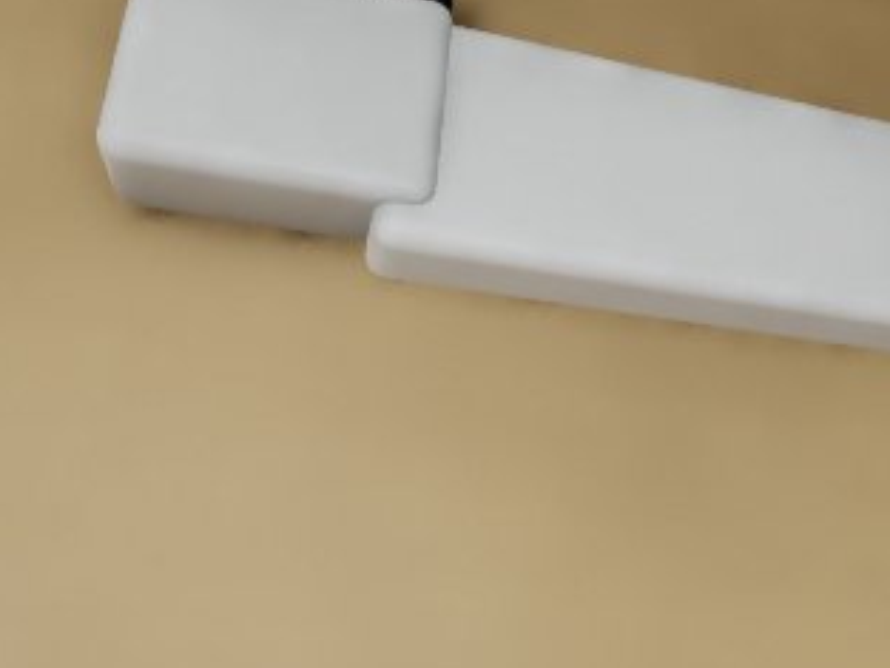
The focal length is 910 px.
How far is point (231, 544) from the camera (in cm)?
22.2
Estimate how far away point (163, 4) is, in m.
0.222
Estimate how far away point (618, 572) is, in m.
0.248
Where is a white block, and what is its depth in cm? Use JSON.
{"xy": [334, 126], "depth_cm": 22.6}
